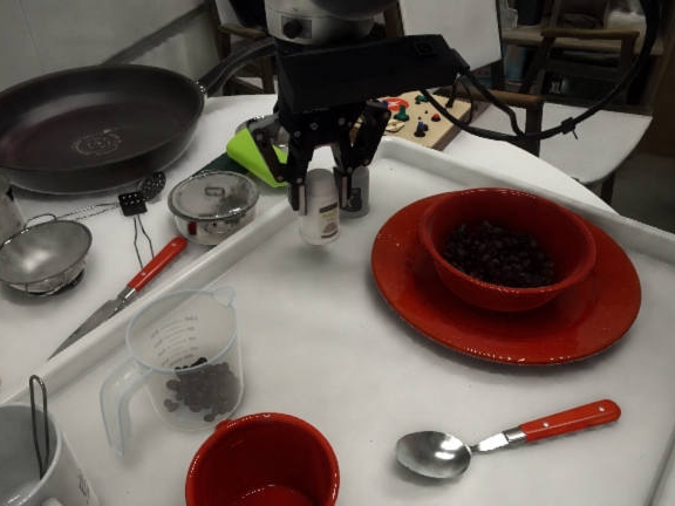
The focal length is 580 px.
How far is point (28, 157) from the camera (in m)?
0.80
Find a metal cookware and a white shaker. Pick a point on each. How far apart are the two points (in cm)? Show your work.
Metal cookware: pixel (212, 196), depth ≈ 65.6 cm
White shaker: pixel (316, 218), depth ≈ 58.0 cm
Offset in the image plane ≈ 12.1 cm
Depth offset = 65.6 − 58.0 = 7.6 cm
Distance = √(offset in the image plane² + depth offset²) = √(12.1² + 7.6²) = 14.3 cm
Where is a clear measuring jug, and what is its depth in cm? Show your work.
Pixel: (202, 387)
Edge pixels: (105, 378), (241, 364)
Size in pixels = √((241 − 105)² + (378 − 364)²) = 137 px
True size ≈ 9.9 cm
Depth = focal length × true size / size in pixels = 580 × 9.9 / 137 = 41.9 cm
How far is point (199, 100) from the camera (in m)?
0.82
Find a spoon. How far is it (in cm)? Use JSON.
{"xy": [444, 449], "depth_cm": 44.6}
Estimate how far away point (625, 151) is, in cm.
141.5
